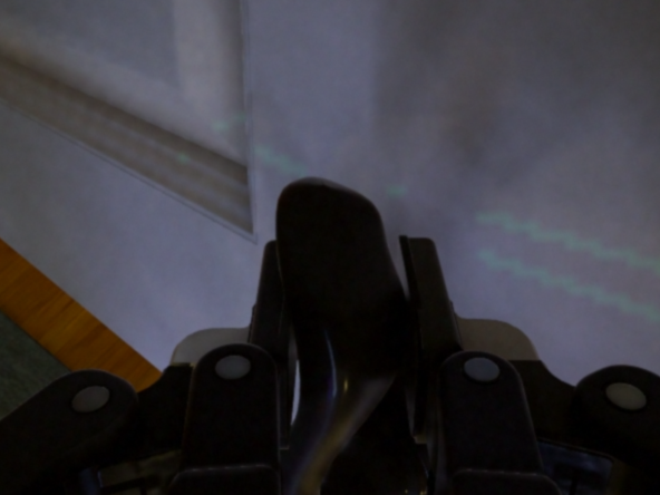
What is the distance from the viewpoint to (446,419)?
0.09 meters

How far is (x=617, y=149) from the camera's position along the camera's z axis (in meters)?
0.12

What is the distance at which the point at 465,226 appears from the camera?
153mm

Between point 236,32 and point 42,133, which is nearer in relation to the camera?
point 236,32

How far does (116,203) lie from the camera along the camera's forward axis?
27.6cm

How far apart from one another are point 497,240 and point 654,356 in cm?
3.9

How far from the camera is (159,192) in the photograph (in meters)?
0.25

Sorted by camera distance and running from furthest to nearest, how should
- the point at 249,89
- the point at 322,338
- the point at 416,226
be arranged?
the point at 249,89 > the point at 416,226 > the point at 322,338

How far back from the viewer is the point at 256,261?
0.22m

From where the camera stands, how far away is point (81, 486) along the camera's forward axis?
8.8 cm

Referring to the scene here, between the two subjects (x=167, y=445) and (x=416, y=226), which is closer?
(x=167, y=445)

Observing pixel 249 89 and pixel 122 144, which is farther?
pixel 122 144

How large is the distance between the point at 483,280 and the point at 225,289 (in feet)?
0.37

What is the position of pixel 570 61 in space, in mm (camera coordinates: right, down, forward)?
(44, -34, 121)

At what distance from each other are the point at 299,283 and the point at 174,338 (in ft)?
0.63

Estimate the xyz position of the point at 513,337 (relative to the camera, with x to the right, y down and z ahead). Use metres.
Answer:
(0.030, 0.014, 0.107)

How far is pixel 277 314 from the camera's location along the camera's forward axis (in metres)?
0.11

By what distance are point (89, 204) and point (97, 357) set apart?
1056 mm

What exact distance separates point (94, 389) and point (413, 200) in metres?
0.09

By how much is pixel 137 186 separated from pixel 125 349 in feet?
3.71

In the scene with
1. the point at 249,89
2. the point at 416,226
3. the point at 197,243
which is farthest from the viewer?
the point at 197,243

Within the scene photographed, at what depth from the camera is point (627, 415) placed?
0.08m

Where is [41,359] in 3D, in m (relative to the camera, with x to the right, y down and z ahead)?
(-0.510, 0.198, 1.170)
